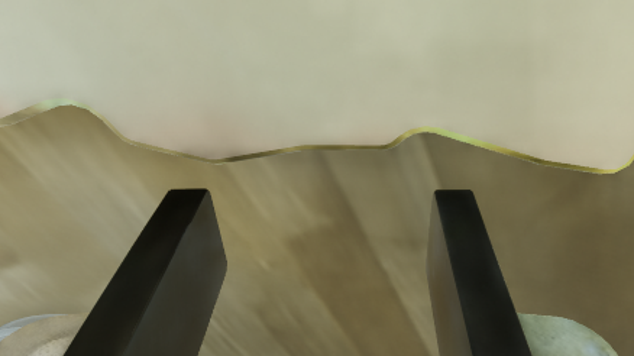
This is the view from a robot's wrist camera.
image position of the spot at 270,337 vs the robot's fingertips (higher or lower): lower
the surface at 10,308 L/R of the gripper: left
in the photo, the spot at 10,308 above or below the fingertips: below
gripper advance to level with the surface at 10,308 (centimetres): 3.6
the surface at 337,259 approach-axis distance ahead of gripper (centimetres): 3.7
